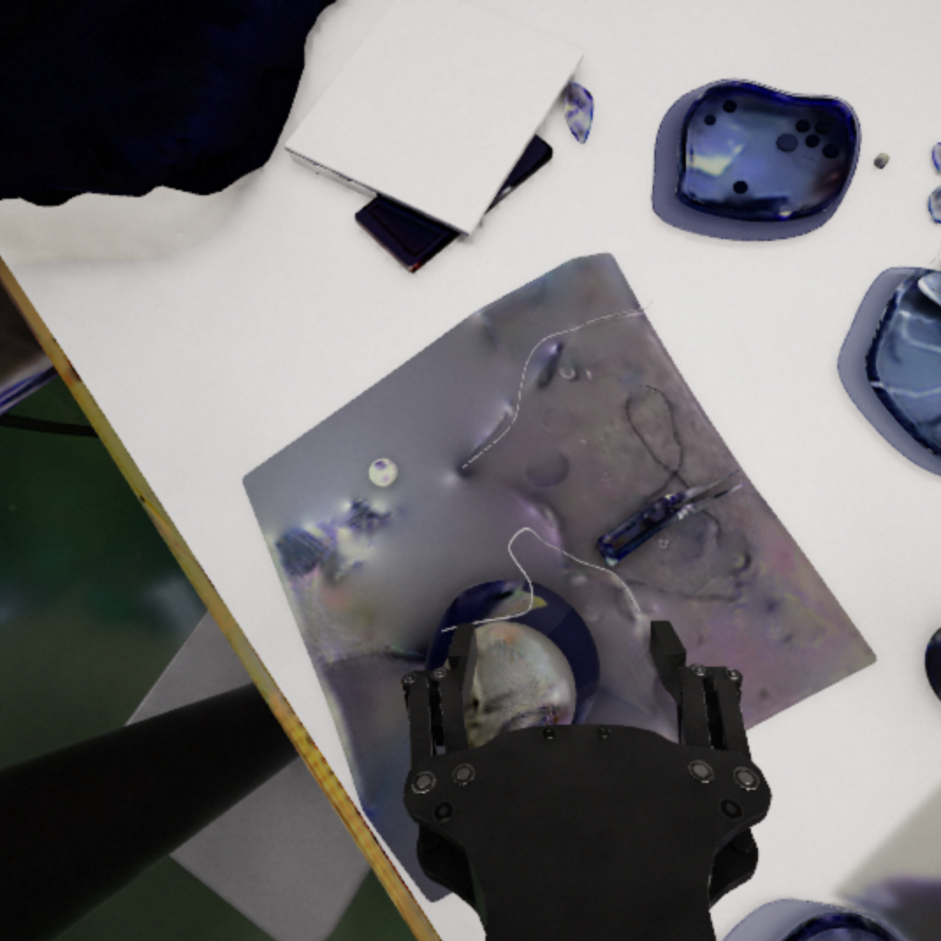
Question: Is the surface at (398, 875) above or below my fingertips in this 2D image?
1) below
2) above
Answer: 1

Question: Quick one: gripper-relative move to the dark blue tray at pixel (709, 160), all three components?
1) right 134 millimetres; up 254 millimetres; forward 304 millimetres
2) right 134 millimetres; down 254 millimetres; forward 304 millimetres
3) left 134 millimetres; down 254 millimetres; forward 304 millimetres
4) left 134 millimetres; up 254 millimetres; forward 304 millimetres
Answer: 1

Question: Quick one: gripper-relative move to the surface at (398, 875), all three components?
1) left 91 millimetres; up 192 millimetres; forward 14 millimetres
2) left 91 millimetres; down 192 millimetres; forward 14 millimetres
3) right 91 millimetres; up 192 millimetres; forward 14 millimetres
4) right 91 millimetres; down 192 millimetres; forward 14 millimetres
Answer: 2

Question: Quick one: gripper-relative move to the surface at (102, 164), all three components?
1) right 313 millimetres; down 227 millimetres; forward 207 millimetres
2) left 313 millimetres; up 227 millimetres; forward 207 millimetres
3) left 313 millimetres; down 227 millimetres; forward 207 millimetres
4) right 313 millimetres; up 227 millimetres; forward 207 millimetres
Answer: 2

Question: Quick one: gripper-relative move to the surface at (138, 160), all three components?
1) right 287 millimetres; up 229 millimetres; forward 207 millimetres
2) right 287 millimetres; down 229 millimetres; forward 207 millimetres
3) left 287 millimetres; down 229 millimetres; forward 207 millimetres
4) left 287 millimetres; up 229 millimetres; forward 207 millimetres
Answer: 4

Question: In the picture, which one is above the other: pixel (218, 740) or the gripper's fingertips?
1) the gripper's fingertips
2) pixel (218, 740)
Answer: 1

